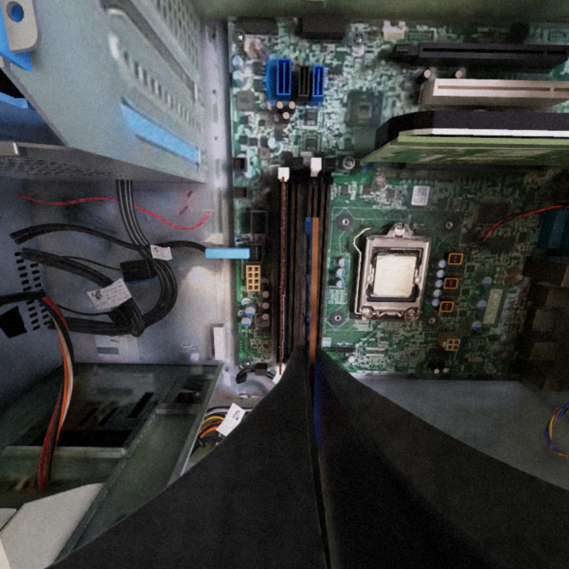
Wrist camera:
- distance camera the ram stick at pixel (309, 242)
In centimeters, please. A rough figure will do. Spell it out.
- eight centimetres
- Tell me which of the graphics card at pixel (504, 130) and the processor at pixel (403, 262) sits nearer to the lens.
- the graphics card
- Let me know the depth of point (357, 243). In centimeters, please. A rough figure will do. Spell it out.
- twenty-one centimetres
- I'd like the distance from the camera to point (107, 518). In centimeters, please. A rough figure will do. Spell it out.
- twelve centimetres
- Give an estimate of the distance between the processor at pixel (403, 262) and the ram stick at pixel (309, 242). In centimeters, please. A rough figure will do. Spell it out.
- fifteen centimetres
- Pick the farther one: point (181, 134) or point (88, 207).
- point (88, 207)
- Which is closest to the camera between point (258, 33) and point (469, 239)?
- point (258, 33)
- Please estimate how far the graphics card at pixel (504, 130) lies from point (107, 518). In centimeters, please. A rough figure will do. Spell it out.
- twenty-five centimetres
